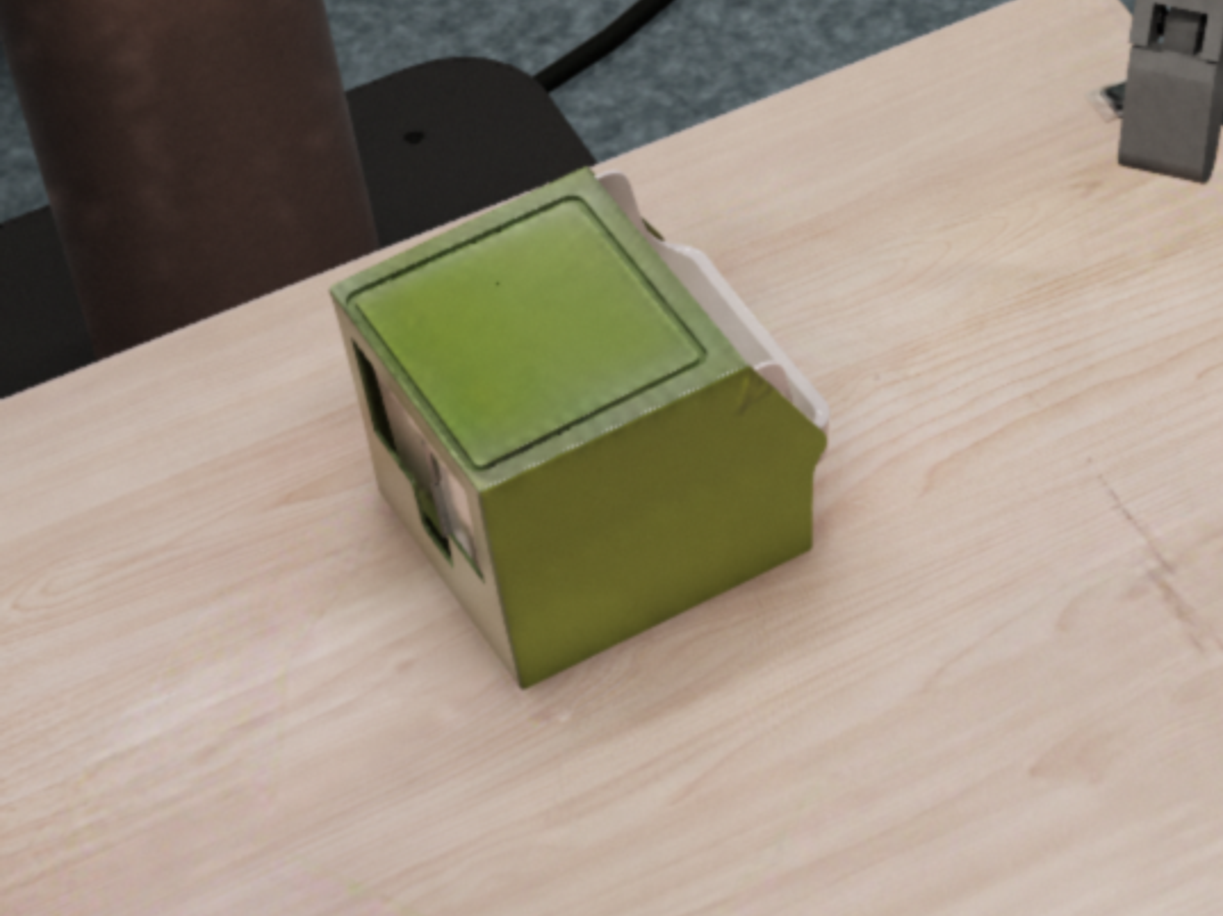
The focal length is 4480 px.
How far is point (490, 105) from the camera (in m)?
2.632
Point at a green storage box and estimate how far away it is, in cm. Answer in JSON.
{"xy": [490, 363], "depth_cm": 181.6}
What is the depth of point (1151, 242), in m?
2.027
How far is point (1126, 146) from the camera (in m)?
1.710
